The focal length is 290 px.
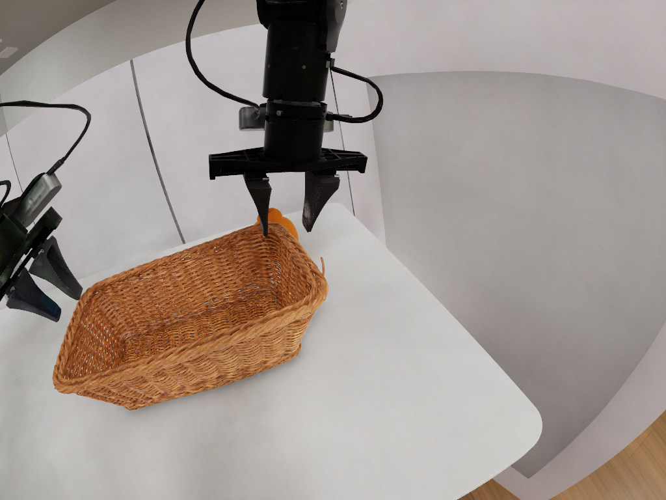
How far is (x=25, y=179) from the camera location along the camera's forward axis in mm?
412

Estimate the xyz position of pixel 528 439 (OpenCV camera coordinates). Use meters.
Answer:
(0.165, 0.160, 0.172)

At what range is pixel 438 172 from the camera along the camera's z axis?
450 mm

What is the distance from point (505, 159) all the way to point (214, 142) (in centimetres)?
52.4

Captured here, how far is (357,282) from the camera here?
0.401 meters

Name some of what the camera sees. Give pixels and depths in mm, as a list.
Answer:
- brown wicker basket [234,349]: 233 mm

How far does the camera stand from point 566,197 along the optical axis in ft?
0.938

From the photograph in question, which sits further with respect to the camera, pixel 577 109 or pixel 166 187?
pixel 166 187

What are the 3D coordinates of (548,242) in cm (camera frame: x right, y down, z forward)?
(29.9, -1.0, 33.1)

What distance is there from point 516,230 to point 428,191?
0.559ft

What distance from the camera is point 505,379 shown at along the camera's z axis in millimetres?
230

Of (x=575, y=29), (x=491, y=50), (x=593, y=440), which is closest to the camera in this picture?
(x=575, y=29)

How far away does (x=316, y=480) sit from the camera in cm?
18.3

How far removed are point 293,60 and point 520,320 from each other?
48.9 cm

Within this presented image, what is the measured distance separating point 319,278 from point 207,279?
180 mm

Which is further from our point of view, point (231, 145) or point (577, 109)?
point (231, 145)

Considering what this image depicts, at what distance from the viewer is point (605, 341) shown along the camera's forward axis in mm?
282

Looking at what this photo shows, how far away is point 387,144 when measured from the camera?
1.698ft
